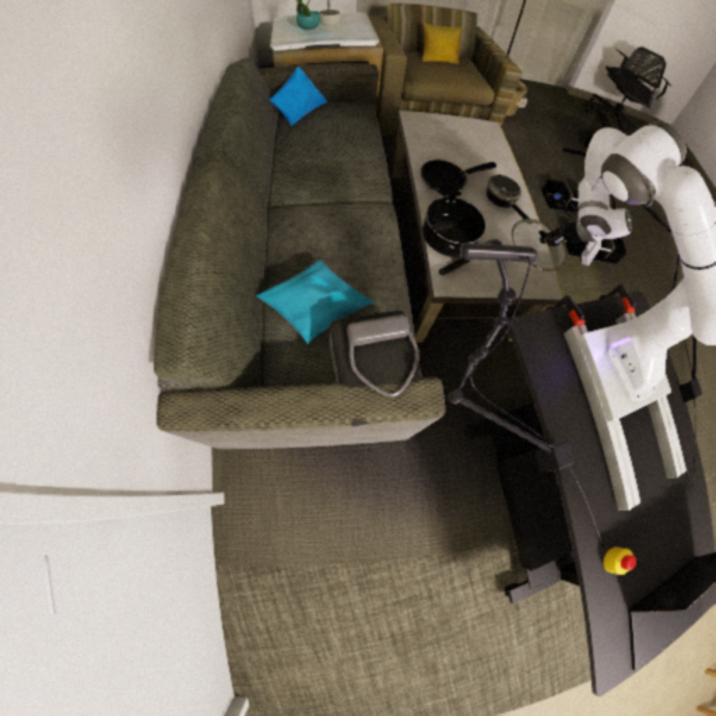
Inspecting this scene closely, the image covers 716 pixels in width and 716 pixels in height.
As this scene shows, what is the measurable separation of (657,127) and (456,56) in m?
2.07

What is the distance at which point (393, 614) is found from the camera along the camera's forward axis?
1290mm

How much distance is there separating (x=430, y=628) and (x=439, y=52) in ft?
10.40

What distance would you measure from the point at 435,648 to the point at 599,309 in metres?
1.49

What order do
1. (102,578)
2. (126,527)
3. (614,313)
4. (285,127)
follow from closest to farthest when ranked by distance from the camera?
1. (102,578)
2. (126,527)
3. (614,313)
4. (285,127)

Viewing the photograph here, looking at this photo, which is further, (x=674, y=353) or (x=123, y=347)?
(x=674, y=353)

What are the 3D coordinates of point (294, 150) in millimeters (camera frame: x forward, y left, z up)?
(1530, 297, 970)

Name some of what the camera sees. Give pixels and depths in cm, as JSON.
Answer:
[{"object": "teal cushion", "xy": [311, 297], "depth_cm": 114.6}, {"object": "black frying pan", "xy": [446, 171], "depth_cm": 147.4}, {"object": "small glass lid", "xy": [513, 189], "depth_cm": 138.3}, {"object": "blue cushion", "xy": [298, 94], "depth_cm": 148.7}, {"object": "laptop", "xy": [656, 617], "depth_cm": 65.1}, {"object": "big pot", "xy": [455, 213], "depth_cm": 136.5}]

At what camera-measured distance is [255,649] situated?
3.943 feet

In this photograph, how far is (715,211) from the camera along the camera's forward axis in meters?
0.41

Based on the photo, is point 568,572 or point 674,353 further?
point 674,353

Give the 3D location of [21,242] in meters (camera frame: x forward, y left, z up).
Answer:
(0.414, 0.558, 0.191)

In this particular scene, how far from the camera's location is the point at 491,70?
1776 millimetres

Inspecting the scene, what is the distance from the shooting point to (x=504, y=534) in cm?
141.5

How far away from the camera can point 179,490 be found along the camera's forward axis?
103.2 cm

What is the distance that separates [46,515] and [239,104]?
1.51m

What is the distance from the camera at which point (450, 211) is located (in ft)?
4.47

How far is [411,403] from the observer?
0.97 meters
